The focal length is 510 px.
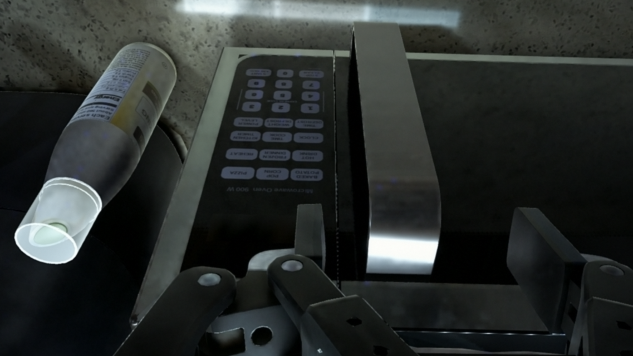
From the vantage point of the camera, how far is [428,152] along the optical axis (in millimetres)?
238

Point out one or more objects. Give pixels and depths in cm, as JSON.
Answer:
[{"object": "bottle", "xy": [117, 102], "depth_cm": 36.2}]

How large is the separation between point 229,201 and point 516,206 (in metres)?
0.15

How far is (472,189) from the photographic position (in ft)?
0.91

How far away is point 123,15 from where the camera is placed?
42.0 cm

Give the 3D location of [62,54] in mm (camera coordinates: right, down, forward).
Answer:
(-219, -107, 444)

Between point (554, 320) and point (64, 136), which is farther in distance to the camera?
point (64, 136)

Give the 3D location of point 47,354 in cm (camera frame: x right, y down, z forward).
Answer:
(-15.8, 10.4, 30.5)

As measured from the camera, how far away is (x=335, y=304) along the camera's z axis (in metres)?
0.10

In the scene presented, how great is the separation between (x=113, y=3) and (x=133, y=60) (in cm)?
5.1

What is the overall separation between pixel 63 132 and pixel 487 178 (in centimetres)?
27.0

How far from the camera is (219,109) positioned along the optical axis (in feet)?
1.08

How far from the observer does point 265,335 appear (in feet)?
0.40

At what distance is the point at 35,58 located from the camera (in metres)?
0.45

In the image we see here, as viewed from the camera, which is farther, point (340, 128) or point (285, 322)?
point (340, 128)

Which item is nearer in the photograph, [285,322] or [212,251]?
[285,322]

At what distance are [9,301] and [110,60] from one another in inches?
8.84

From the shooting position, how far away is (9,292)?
12.18 inches
